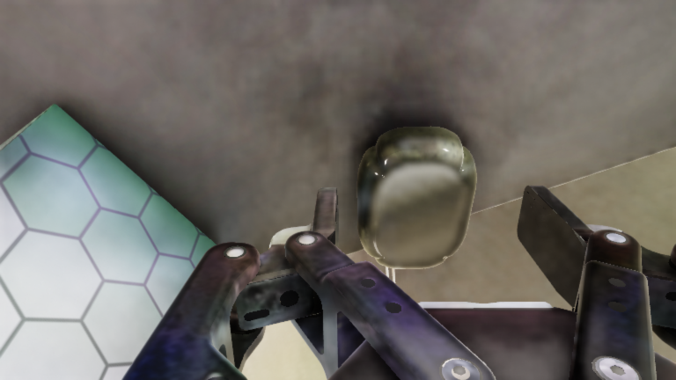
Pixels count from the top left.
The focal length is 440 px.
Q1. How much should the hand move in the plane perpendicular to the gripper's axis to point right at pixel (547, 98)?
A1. 44 mm to the right and 38 mm up

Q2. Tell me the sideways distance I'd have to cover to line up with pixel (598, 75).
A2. 59 mm to the right

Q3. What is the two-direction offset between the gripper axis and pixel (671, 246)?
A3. 164 mm to the right and 64 mm down

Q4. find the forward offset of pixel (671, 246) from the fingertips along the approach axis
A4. 75 mm

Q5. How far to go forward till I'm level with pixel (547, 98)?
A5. 10 mm

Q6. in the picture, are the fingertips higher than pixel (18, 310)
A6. yes

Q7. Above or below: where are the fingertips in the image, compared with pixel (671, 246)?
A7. above

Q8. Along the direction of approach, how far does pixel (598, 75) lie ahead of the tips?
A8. 8 mm

